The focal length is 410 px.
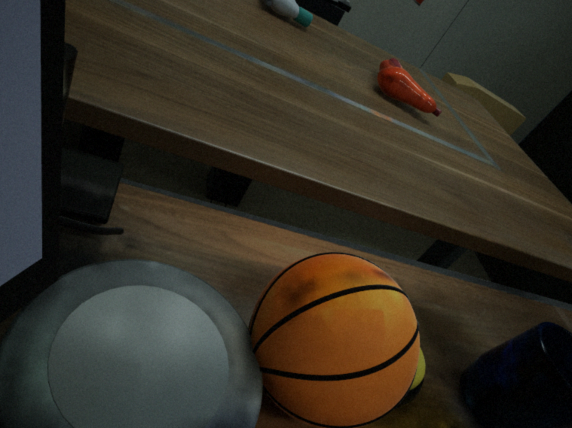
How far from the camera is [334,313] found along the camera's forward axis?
0.246 m

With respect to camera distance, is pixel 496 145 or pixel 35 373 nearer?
pixel 35 373

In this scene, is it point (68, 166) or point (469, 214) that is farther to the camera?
point (469, 214)

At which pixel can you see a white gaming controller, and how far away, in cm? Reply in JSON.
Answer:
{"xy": [282, 5], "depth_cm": 84.2}

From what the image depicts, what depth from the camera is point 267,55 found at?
0.666 metres

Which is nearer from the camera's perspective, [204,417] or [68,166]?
[204,417]

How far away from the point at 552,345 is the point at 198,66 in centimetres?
49.7

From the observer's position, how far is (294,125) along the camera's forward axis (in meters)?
0.530

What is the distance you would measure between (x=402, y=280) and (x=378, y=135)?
251 mm

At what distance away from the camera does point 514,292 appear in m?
0.611

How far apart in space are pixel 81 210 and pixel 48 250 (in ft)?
0.614

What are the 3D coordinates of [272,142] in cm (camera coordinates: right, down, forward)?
(-1.5, -8.2, 47.1)

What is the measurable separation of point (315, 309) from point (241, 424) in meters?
0.077

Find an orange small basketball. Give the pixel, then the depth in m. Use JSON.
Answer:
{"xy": [341, 337], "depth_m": 0.240}

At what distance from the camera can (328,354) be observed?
23.9cm

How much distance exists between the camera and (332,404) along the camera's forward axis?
24.3cm

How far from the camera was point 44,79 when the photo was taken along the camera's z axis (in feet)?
0.382

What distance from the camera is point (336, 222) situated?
6.697 feet

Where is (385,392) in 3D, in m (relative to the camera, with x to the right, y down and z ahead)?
(0.059, 0.107, 0.247)
